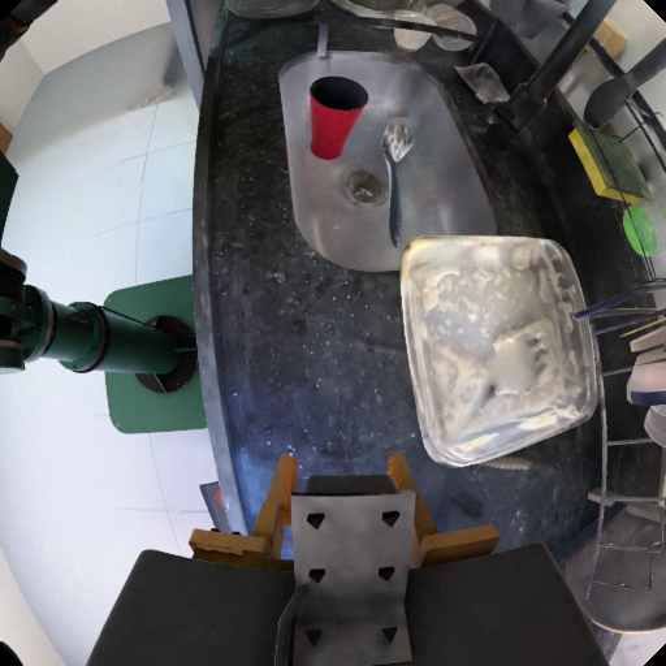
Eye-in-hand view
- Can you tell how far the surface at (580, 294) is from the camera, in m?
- ~0.286 m
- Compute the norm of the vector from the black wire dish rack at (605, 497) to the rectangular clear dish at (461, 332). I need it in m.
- ~0.211 m
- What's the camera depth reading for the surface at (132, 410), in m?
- ~0.868 m
